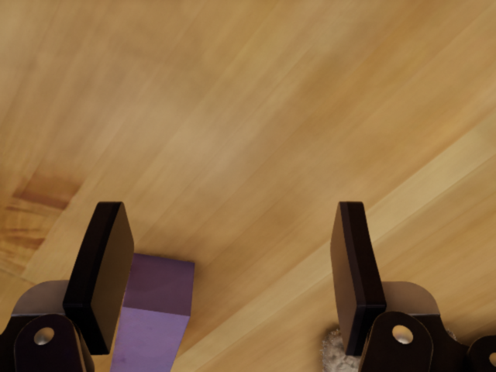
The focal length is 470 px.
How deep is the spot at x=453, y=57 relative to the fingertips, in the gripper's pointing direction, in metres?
about 0.08 metres

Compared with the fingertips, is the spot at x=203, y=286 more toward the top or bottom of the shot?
bottom

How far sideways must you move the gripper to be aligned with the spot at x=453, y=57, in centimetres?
9 centimetres to the right

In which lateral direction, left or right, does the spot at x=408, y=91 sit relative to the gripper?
right

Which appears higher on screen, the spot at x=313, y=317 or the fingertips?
the fingertips

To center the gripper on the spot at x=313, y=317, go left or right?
right

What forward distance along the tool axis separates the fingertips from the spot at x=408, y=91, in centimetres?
about 8 centimetres

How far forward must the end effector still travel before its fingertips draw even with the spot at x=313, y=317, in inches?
about 3 inches

